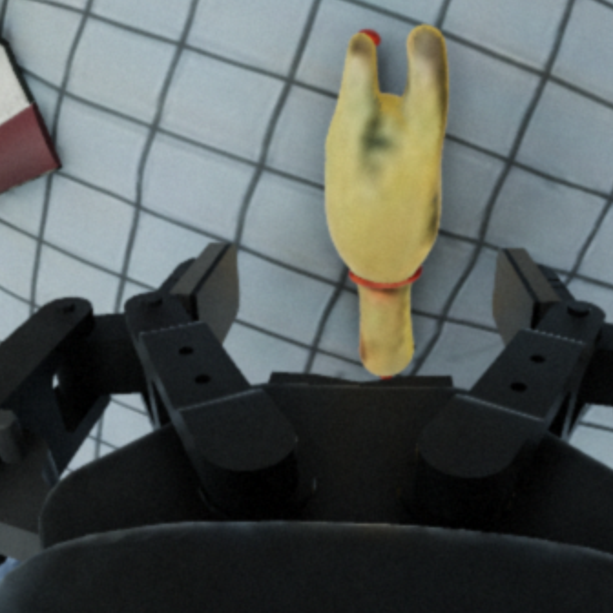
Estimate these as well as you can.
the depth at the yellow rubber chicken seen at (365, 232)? 18.7cm.
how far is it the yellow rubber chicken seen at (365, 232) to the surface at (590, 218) 10.0cm.
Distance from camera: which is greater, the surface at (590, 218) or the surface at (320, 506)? The surface at (590, 218).
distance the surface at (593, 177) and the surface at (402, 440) 17.4cm.
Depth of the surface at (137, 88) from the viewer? 20.7cm.
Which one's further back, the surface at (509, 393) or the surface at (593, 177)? The surface at (593, 177).
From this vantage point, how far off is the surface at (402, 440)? 7.8cm.
